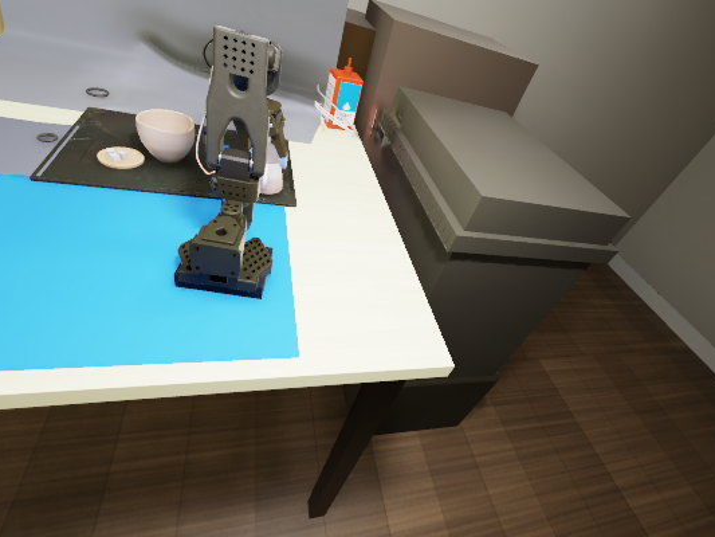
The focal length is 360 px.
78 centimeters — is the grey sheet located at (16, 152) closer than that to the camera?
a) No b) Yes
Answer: b
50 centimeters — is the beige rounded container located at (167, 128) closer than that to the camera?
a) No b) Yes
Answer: a
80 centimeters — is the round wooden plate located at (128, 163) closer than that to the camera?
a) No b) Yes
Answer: b
